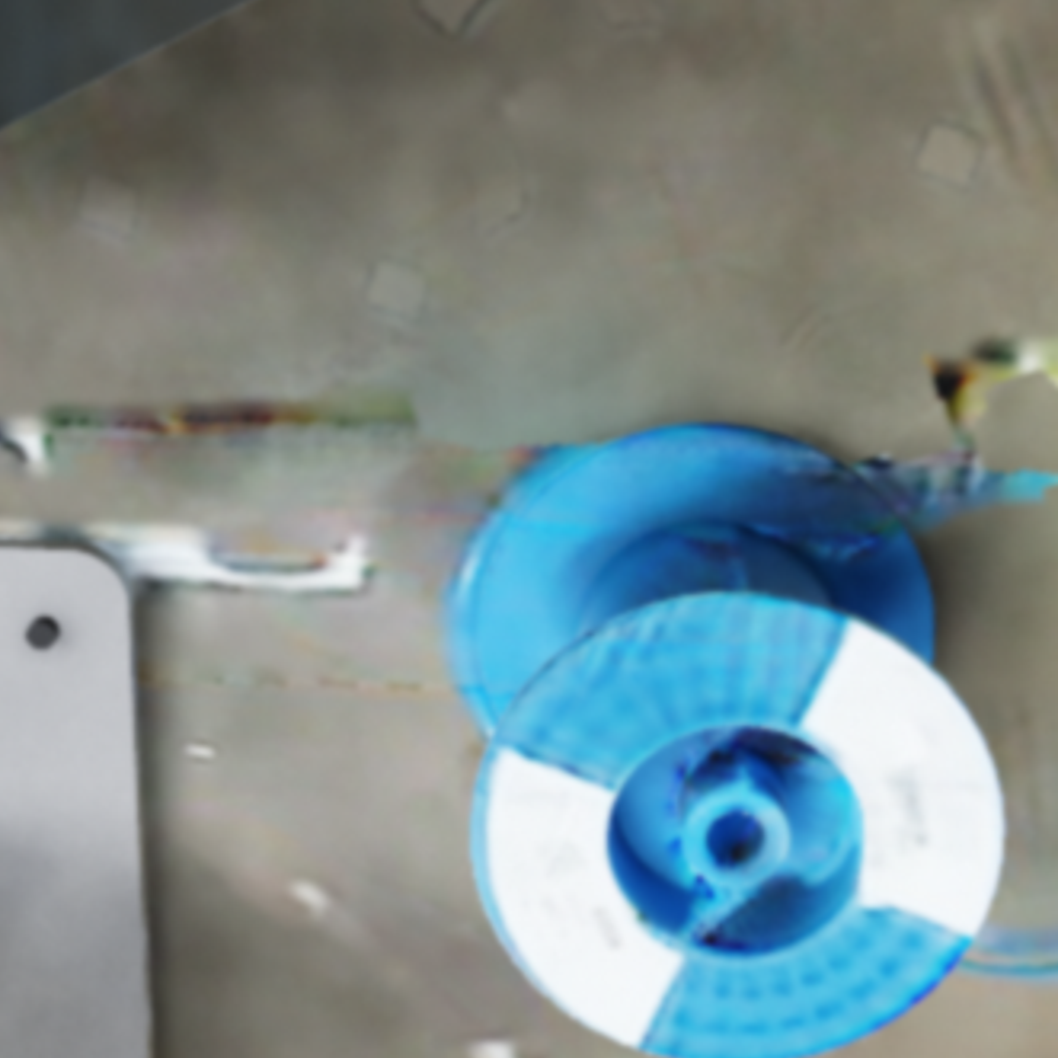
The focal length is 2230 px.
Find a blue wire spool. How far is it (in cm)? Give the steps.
Location: (743, 615)
Opposite edges: (489, 743), (983, 743)
Size in pixels = 983 - 489 = 494 px
True size: about 20.7 cm
Depth = focal length * true size / size in pixels = 2230 * 20.7 / 494 = 93.4 cm
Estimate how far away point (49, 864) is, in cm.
122.3
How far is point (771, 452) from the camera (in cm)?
114.9
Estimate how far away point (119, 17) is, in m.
0.725
